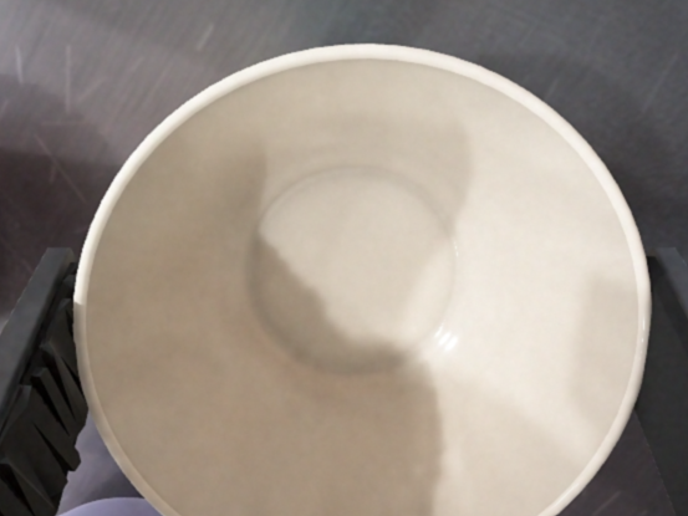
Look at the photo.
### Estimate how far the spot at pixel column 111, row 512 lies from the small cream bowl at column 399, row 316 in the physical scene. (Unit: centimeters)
10.7 centimetres

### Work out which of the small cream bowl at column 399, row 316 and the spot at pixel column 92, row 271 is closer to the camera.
the spot at pixel column 92, row 271

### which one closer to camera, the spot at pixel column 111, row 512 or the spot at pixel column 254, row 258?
the spot at pixel column 254, row 258

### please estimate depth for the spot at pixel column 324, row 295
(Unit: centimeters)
14.3 centimetres

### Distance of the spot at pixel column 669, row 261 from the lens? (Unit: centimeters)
10.2 centimetres

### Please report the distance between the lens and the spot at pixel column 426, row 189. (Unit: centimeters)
13.6 centimetres

